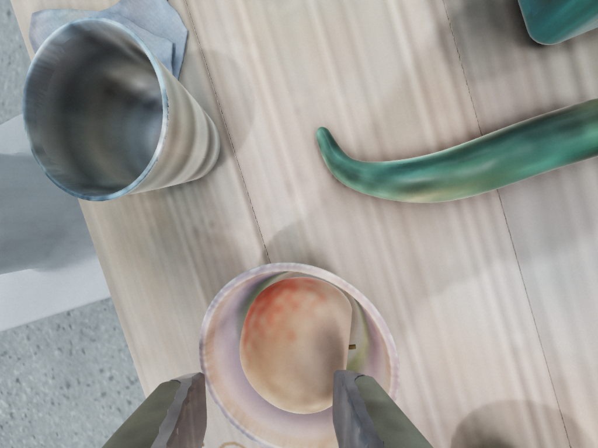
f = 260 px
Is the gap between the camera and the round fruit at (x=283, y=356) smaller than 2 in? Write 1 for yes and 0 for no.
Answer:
0
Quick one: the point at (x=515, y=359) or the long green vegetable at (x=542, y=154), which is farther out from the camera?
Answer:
The point at (x=515, y=359)
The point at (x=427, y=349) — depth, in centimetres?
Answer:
16.6 cm
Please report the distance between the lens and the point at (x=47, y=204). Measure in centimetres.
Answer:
36.0 cm
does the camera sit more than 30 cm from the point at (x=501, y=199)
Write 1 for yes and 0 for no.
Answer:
0
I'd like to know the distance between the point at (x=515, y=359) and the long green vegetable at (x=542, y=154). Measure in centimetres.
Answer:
12.2 cm
